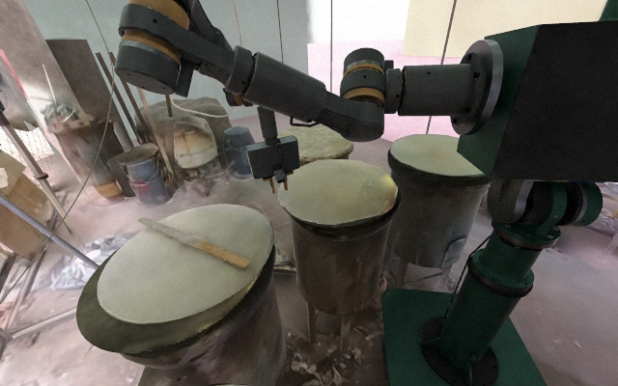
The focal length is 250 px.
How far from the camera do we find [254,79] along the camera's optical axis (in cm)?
35.2

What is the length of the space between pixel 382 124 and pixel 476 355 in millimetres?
828

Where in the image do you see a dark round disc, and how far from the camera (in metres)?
(98,318), 0.479 metres

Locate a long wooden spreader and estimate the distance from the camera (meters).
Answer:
(202,246), 0.602 meters

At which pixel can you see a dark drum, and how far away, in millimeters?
(329, 270), 826 millimeters

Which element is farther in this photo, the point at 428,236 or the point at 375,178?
the point at 428,236

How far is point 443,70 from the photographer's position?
17.59 inches

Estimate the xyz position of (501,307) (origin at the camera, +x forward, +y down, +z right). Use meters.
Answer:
(0.660, 0.303, 0.510)

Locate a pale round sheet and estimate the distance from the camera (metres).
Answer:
(321, 181), 0.861 metres

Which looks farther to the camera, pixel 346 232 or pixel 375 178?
pixel 375 178

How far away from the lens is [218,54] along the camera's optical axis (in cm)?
33.8

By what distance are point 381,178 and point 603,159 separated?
512 millimetres

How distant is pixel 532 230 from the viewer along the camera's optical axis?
0.551 m

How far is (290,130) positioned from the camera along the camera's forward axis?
1.365m

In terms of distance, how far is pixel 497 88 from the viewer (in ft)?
1.317

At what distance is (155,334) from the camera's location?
445mm

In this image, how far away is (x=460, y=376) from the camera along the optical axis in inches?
32.78

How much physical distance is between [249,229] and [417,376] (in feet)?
2.512

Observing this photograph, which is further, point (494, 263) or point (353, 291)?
point (353, 291)

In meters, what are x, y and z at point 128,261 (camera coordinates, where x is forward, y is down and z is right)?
(0.592, 0.164, -0.427)

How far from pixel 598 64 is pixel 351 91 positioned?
0.359 m
